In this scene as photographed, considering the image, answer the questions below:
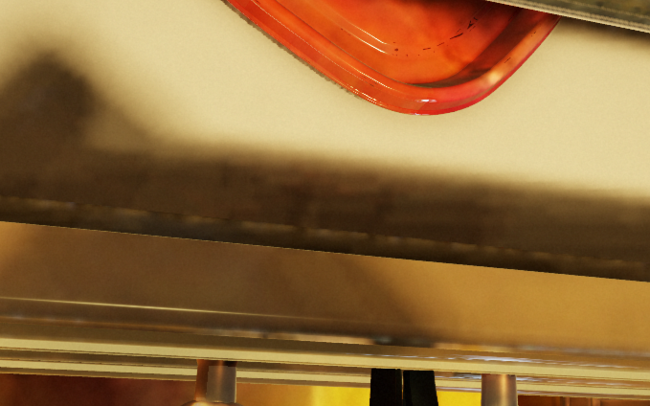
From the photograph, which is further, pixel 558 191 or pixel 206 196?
pixel 558 191

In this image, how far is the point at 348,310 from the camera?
16.6 cm

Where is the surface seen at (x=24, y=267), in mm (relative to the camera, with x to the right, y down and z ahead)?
(-45, 10, 151)

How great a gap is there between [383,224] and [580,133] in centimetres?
8.7

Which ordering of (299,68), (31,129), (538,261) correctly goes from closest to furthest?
(538,261) → (31,129) → (299,68)

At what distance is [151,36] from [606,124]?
166mm

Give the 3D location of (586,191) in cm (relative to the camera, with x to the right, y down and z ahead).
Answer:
(9.4, -0.4, 34.3)

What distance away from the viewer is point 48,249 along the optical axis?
152mm

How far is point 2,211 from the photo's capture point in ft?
0.579

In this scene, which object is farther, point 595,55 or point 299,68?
point 595,55

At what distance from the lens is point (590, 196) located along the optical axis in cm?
34.3

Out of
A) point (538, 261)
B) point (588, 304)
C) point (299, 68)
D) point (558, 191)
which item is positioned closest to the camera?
point (588, 304)

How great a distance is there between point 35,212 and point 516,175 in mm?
197

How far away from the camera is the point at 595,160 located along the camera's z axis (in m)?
0.347

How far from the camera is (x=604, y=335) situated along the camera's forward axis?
0.181 meters

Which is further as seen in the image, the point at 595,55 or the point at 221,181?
the point at 595,55

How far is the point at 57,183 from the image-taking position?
0.284m

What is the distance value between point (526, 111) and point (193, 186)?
123mm

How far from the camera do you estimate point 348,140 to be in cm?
31.7

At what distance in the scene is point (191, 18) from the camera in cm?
30.7

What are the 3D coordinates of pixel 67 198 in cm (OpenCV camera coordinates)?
(-7.4, -0.1, 28.4)

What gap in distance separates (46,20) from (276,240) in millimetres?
138

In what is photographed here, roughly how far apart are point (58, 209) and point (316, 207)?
0.448ft
